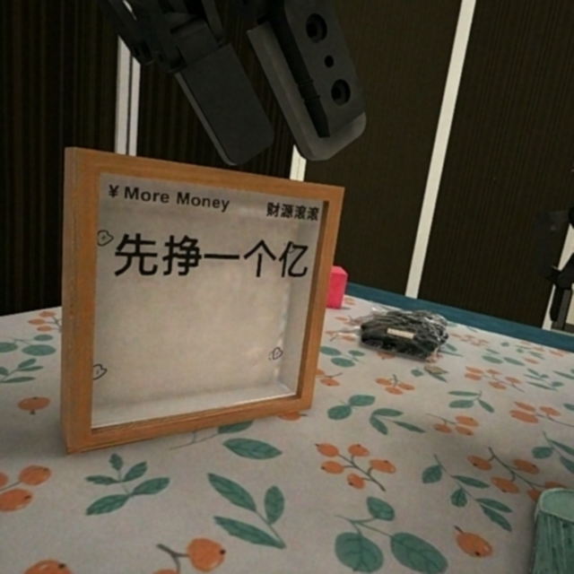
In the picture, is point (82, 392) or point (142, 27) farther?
point (82, 392)

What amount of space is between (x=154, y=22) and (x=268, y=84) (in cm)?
5.5

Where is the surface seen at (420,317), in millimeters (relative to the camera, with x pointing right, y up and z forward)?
(229, -52, 770)

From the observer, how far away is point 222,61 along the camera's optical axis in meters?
0.159

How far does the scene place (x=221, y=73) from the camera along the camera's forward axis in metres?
0.159

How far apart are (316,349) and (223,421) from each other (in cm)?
10.9

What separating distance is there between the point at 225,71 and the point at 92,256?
19.0 centimetres

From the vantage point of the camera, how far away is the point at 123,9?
159 mm

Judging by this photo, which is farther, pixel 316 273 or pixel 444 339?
pixel 444 339

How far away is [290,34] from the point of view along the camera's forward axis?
10.6cm

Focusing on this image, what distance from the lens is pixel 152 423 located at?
0.360 metres

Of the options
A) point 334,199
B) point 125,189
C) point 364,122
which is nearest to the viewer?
point 364,122

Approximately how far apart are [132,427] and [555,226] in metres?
0.397

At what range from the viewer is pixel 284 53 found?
11.2 cm

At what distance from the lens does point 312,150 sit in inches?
4.87

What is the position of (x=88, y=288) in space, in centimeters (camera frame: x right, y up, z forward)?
(-13.7, -0.1, 30.8)

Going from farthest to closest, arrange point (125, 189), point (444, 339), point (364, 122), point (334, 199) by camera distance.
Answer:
point (444, 339)
point (334, 199)
point (125, 189)
point (364, 122)

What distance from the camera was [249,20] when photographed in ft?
0.348

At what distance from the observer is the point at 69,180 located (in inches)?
11.83

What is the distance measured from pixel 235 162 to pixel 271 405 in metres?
0.296

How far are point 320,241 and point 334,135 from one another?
0.925 ft

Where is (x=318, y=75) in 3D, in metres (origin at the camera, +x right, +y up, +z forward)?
(0.008, 0.053, 0.112)

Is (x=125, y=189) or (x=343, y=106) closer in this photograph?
(x=343, y=106)
